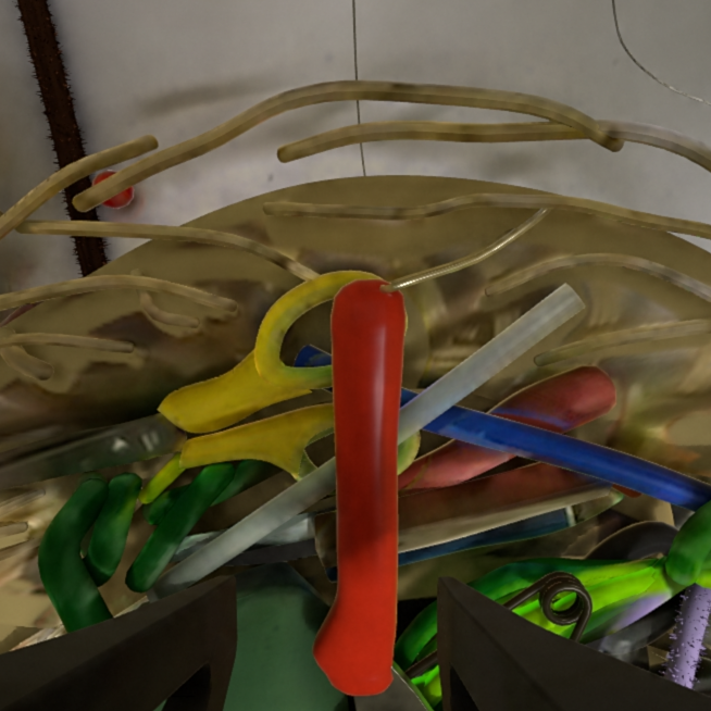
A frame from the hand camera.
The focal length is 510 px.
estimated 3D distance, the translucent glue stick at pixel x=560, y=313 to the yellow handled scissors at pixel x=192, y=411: 0.09 meters.
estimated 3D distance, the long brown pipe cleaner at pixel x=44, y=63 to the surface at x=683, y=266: 0.18 meters.
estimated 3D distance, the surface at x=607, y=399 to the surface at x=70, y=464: 0.14 meters.
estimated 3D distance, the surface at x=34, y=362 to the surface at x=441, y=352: 0.10 meters.
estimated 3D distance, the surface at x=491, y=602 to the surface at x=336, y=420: 0.05 meters.
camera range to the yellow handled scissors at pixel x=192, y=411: 0.13 meters.
